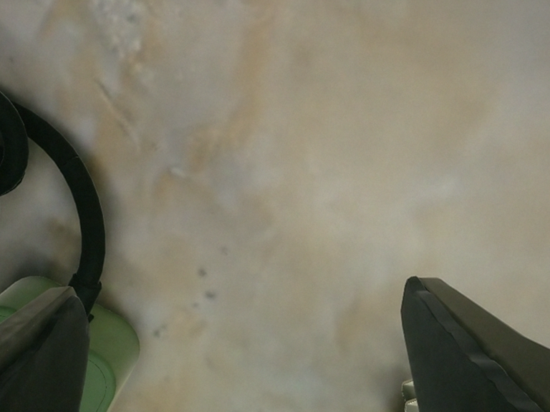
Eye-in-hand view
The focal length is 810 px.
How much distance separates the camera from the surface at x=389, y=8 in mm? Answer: 228 millimetres
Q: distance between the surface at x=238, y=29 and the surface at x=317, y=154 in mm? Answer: 43 millimetres
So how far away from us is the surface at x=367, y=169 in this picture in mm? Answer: 238 millimetres
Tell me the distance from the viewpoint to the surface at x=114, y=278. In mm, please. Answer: 252 millimetres
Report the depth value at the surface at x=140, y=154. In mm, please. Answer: 243 millimetres
